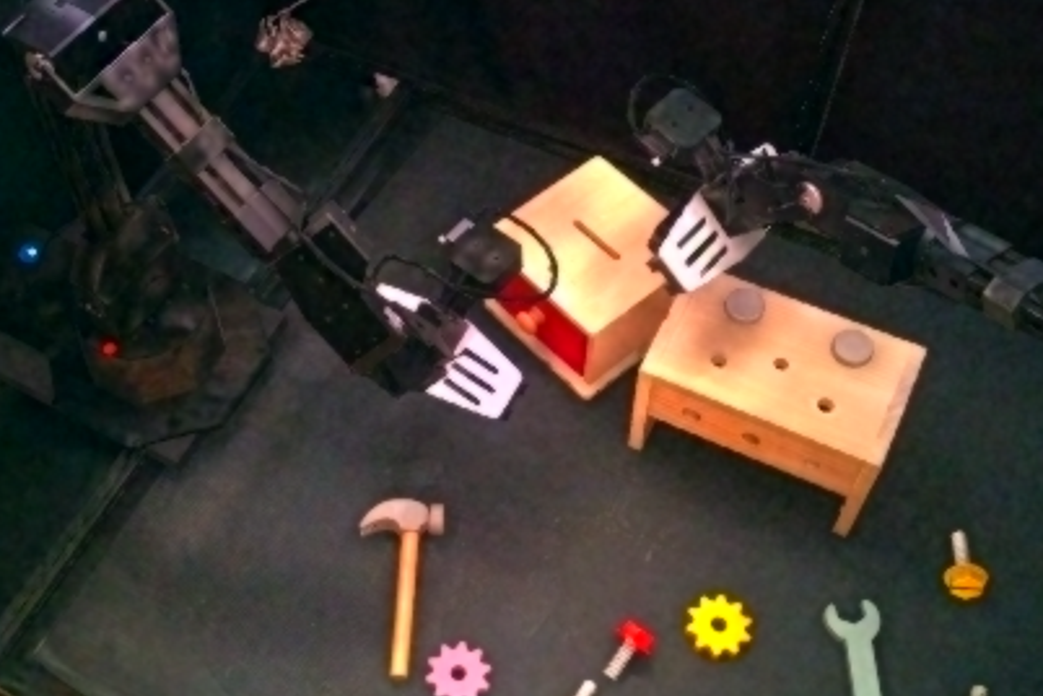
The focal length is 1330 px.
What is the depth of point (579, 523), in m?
1.176
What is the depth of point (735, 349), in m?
1.119
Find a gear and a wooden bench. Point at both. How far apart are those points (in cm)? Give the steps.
Gear: at (468, 686), depth ≈ 108.8 cm
Wooden bench: at (852, 429), depth ≈ 107.1 cm
Gap in the image plane ≈ 37.5 cm
Depth gap = 108.8 − 107.1 = 1.7 cm
Total distance = √(gap in the image plane² + depth gap²) = √(37.5² + 1.7²) = 37.5 cm
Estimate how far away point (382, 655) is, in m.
1.116
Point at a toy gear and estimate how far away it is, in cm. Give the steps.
Location: (732, 632)
Opposite edges: (713, 659), (723, 595)
Size in the image = √((723 − 713)² + (659 − 595)²) = 65 px
Actual size ≈ 5.6 cm
Distance from the camera = focal length × actual size / size in the image = 1330 × 5.6 / 65 = 114.6 cm
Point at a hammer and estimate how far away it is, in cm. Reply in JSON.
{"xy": [411, 518], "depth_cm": 115.7}
